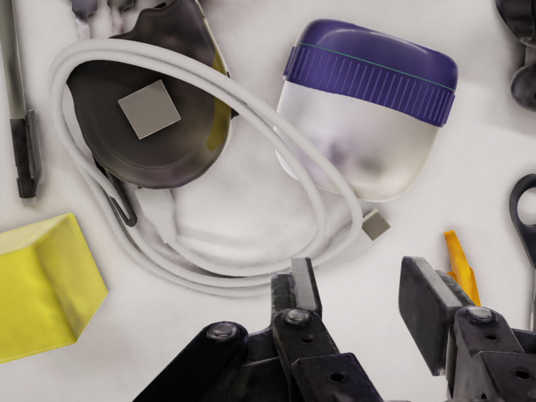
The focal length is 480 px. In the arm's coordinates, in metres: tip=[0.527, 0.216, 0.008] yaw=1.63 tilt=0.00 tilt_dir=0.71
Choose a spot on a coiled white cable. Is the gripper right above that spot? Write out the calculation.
Coiled white cable: pixel (354, 237)
Going straight down, the gripper lands at: (323, 205)
Offset right in the picture ≈ 0.010 m
Offset up in the picture ≈ -0.006 m
Picture right, in the arm's axes = (cos(yaw), sin(yaw)) = (cos(1.63), sin(1.63)) = (-0.059, 0.998)
Picture up, in the arm's axes = (-sin(yaw), cos(yaw)) = (-0.998, -0.059)
Move = offset right * picture right + offset up * picture up = 0.010 * (-0.059, 0.998) + (-0.006) * (-0.998, -0.059) = (0.005, 0.010) m
Goal = tip + move = (0.527, 0.216) + (0.005, 0.010) = (0.532, 0.226) m
Length of the move = sqrt(0.005^2 + 0.010^2) = 0.011 m
Lined up (within 0.02 m)? 0.011 < 0.02, so yes
